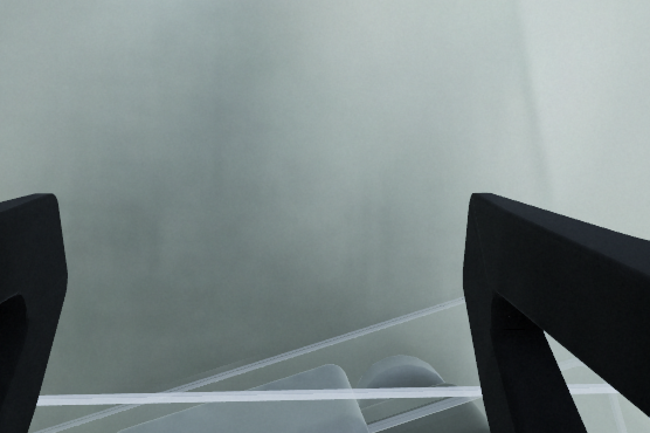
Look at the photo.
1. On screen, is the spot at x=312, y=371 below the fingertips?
yes
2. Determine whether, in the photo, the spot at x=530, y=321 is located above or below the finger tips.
below
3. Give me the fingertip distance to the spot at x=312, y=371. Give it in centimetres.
9.2 cm
